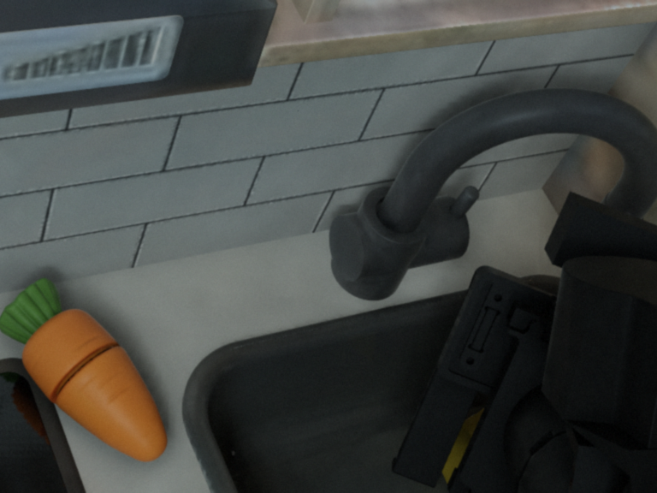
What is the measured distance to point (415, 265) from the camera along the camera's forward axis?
65.0 cm

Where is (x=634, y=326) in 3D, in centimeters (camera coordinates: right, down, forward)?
(9.8, 2.6, 43.1)

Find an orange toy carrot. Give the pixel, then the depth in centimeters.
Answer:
(107, 377), 55.0 centimeters

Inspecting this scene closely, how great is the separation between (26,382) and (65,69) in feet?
0.90

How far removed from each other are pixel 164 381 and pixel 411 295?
0.459 feet

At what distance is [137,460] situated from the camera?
0.56 metres

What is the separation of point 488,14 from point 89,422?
0.26m

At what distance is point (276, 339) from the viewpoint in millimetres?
622

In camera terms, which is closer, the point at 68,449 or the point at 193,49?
the point at 193,49

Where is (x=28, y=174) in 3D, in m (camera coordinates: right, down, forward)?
(-0.121, -0.029, 0.536)

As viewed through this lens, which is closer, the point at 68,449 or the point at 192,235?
the point at 68,449

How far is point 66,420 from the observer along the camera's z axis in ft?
1.88

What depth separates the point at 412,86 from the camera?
0.60m

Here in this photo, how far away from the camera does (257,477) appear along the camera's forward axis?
652mm

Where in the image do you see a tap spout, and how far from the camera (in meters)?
[644,175], 0.611 meters

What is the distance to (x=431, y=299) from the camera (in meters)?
0.66

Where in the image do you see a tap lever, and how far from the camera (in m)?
(457, 222), 0.652 m

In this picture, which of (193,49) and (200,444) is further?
(200,444)

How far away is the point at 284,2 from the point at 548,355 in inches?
6.56

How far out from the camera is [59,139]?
526mm
